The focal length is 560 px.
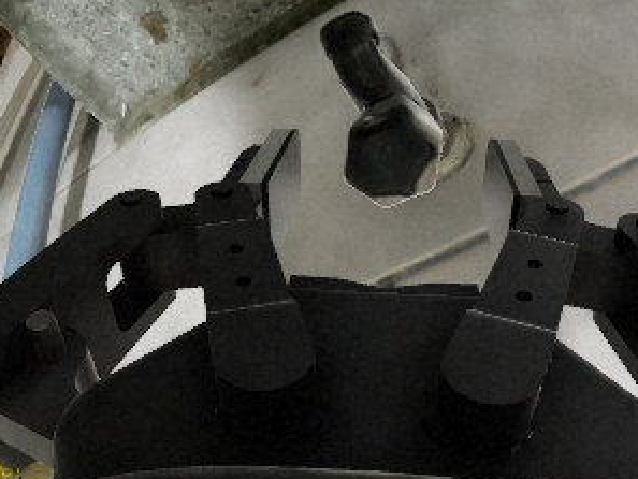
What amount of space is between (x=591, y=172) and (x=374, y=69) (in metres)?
0.084

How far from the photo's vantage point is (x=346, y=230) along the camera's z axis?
23.3 centimetres

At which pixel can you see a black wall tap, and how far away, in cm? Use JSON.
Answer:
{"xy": [351, 65], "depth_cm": 17.8}

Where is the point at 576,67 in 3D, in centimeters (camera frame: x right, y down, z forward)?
(10.5, -6.9, 20.5)

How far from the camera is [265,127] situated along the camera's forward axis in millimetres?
309

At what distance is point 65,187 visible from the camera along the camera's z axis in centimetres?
44.0

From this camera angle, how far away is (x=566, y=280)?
78 millimetres

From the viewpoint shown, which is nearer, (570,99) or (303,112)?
(570,99)

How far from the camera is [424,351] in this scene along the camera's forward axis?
76 mm

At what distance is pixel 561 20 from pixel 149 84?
0.301m

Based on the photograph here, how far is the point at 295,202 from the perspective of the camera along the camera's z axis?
0.156m

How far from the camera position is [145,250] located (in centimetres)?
11.3

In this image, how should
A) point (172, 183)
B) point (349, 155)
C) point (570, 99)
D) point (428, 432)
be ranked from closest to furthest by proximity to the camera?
point (428, 432), point (349, 155), point (570, 99), point (172, 183)

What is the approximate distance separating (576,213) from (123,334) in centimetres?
9.3

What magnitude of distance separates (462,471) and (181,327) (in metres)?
0.219

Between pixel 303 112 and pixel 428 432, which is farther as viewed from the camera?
pixel 303 112

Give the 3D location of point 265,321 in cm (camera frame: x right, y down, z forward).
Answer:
(-0.7, 1.0, 6.9)

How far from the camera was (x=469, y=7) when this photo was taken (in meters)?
0.264
